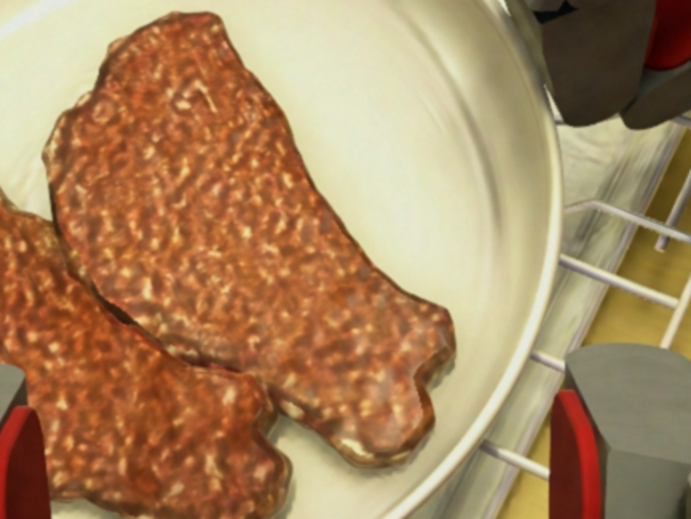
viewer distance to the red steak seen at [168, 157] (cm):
30.7
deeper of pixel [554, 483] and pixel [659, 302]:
pixel [659, 302]
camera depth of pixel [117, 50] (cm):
32.4
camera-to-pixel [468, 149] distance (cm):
31.2
